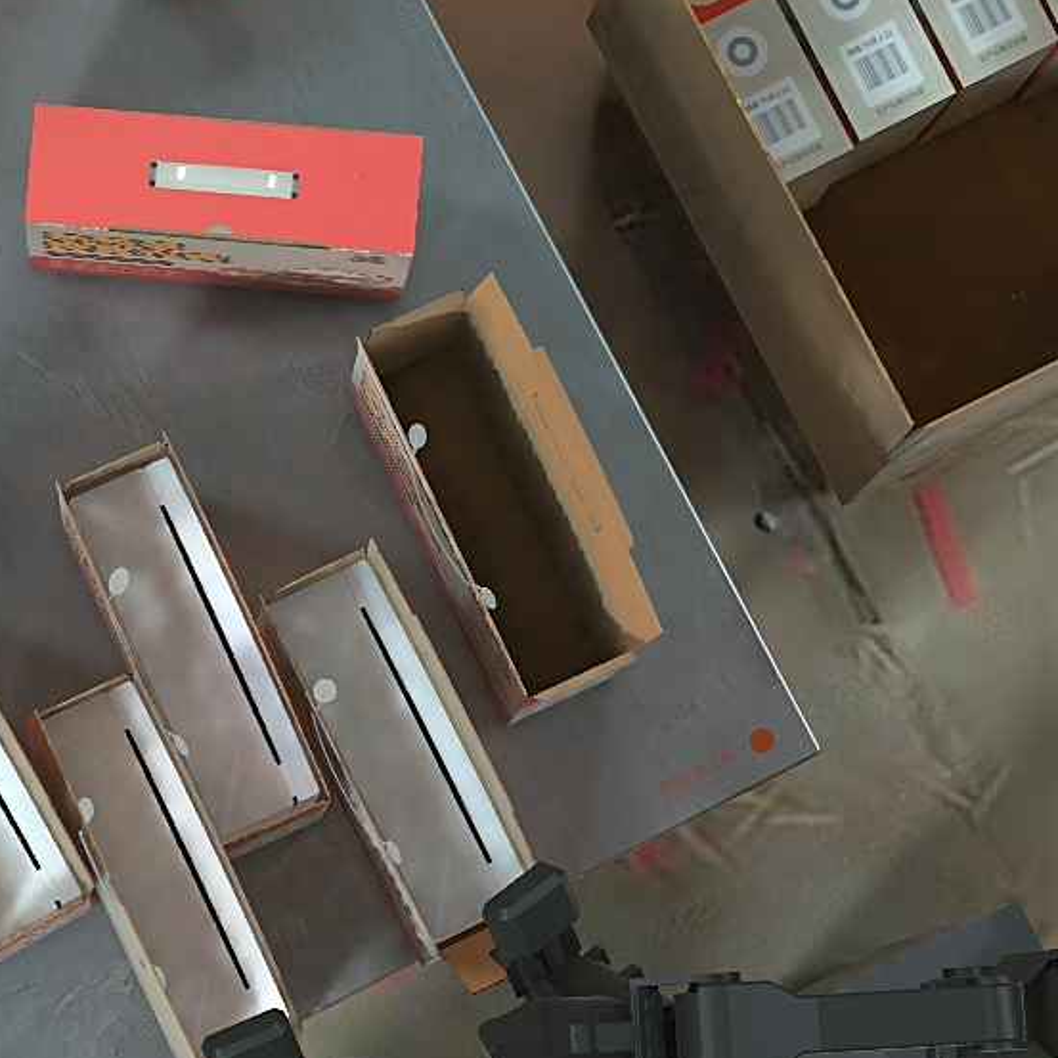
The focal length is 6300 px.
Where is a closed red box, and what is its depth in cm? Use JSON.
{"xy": [330, 236], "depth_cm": 447.4}
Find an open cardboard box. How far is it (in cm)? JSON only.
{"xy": [569, 582], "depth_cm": 464.2}
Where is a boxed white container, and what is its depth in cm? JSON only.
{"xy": [25, 858], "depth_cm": 444.3}
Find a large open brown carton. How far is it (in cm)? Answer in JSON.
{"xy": [955, 331], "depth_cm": 520.9}
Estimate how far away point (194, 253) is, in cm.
455.2
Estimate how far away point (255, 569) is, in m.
4.674
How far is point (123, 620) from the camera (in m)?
4.461
